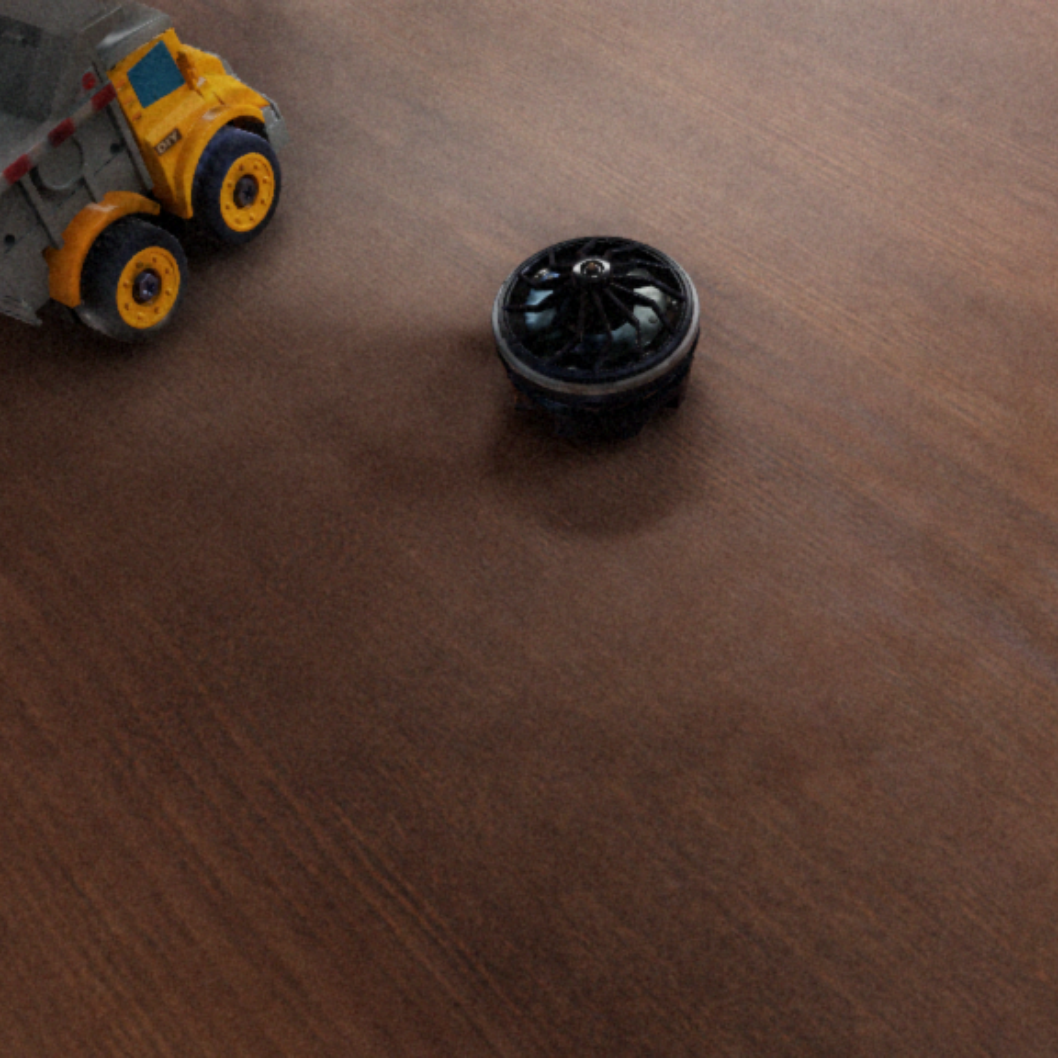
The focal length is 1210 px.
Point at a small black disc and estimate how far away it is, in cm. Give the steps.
Location: (574, 357)
Edges: (494, 338), (697, 338)
Apparent size = 697 - 494 = 203 px
True size ≈ 4.9 cm
Depth = focal length * true size / apparent size = 1210 * 4.9 / 203 = 29.2 cm
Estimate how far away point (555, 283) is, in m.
0.29
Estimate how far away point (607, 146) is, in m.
0.37
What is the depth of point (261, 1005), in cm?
23.1
